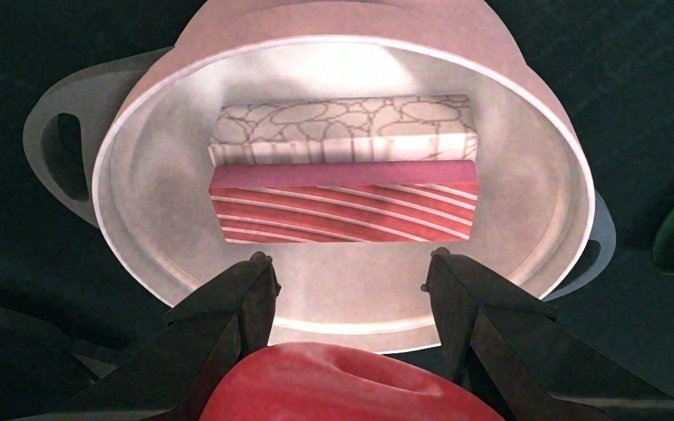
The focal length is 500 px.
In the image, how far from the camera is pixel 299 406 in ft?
0.191

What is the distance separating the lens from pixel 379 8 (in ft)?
0.276

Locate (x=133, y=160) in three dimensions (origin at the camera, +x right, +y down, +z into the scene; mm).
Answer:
(-48, -12, 117)

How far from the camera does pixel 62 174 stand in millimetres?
123

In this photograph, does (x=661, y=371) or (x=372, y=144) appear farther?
(x=661, y=371)

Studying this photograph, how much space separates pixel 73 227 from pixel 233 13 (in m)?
0.152

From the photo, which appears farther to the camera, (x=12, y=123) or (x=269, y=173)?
(x=12, y=123)

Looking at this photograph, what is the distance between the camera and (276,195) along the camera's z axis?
139 millimetres

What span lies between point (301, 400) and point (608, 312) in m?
0.243

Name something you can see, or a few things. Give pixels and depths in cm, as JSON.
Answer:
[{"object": "meat slice", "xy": [389, 207], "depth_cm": 14.1}, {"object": "white block", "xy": [350, 129], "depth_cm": 14.0}]

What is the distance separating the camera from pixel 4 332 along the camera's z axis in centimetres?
23.8

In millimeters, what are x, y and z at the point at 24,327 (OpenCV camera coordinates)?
(-151, 57, 239)

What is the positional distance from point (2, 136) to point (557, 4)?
183 millimetres

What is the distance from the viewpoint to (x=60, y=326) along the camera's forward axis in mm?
283

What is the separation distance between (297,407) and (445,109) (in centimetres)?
10.6

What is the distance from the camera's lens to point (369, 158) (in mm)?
142

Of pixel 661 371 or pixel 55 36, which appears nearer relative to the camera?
pixel 55 36

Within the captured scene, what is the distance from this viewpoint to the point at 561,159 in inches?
4.14
